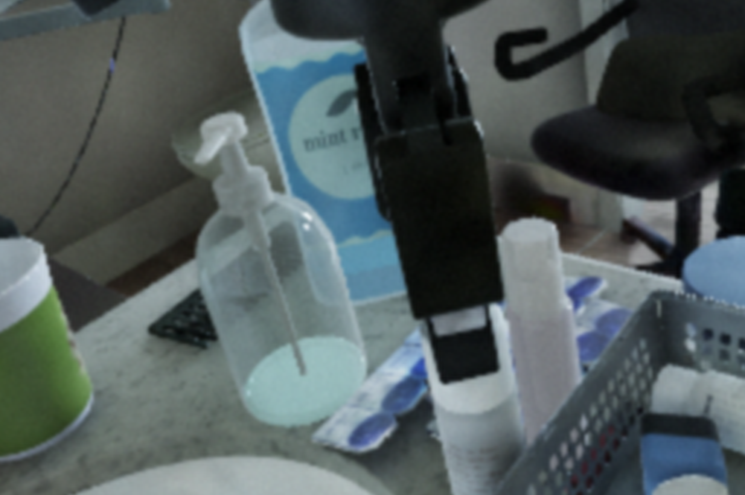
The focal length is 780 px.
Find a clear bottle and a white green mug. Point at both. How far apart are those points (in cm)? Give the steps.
Clear bottle: pixel (307, 324), depth ≈ 40.9 cm
White green mug: pixel (10, 327), depth ≈ 42.5 cm
Difference in the image plane ≈ 16.4 cm
Depth difference = 42.5 − 40.9 = 1.6 cm
Straight-line distance = √(difference in the image plane² + depth difference²) = √(16.4² + 1.6²) = 16.5 cm
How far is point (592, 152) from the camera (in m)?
1.61
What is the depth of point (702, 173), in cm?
147.5
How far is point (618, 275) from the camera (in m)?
0.51
